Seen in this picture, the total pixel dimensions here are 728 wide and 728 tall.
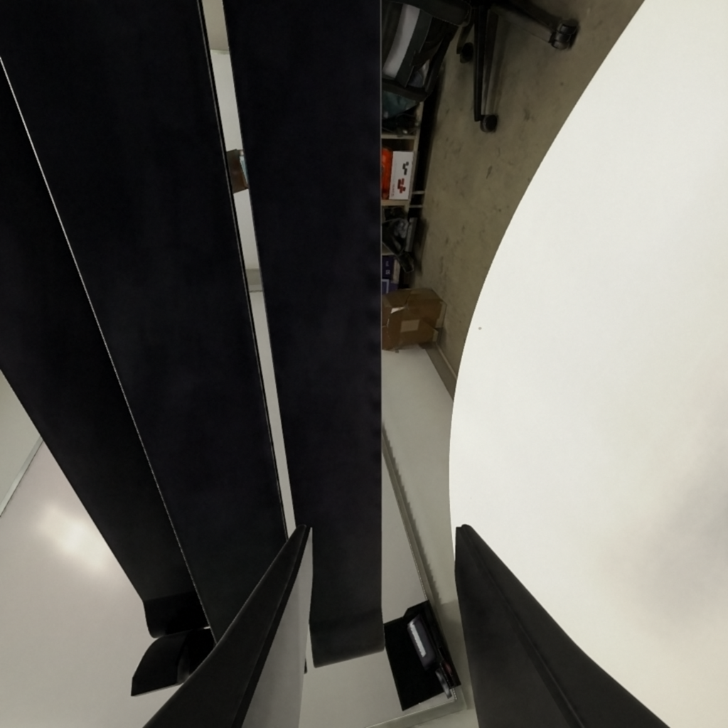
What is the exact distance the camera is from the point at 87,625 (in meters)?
1.036

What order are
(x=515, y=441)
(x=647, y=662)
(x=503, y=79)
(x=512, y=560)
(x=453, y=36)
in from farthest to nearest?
1. (x=503, y=79)
2. (x=453, y=36)
3. (x=512, y=560)
4. (x=515, y=441)
5. (x=647, y=662)

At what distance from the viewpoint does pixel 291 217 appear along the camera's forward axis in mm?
61

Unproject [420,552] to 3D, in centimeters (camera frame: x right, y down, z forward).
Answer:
(21.0, 70.0, 125.1)

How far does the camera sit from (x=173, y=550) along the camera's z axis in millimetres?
103

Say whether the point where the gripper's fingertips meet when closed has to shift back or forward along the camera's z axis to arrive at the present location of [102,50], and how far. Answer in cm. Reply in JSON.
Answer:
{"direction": "back", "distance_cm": 2.5}

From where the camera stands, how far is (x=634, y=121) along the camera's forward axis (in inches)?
7.02

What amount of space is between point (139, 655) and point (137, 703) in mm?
107

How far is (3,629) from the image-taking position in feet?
3.342

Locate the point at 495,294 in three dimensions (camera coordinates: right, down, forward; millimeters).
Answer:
(122, -65, 314)

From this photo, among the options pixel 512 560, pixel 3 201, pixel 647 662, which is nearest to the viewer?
pixel 3 201

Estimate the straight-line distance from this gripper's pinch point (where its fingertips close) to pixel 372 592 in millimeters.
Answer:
50

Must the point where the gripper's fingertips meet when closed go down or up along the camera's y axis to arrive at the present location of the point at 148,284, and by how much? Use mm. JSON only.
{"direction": "up", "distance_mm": 51}

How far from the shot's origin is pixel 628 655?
21.2 cm

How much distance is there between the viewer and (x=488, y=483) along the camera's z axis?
1.178 feet

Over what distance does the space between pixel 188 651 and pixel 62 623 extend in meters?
1.459

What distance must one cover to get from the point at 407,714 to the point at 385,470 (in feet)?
2.433

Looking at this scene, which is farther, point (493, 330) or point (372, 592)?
point (493, 330)

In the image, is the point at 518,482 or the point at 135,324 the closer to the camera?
the point at 135,324

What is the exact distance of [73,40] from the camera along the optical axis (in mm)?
42

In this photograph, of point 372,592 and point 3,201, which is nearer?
point 3,201

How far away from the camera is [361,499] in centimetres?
8.9

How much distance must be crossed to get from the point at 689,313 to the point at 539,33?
1339 mm

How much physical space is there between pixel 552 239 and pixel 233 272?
0.827 feet

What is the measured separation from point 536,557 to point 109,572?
1.425 metres

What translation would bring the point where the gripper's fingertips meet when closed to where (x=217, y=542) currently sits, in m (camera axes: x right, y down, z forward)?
(-0.039, 0.005, 0.014)

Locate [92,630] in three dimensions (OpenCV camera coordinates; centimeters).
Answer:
(-82.8, 81.3, 102.7)
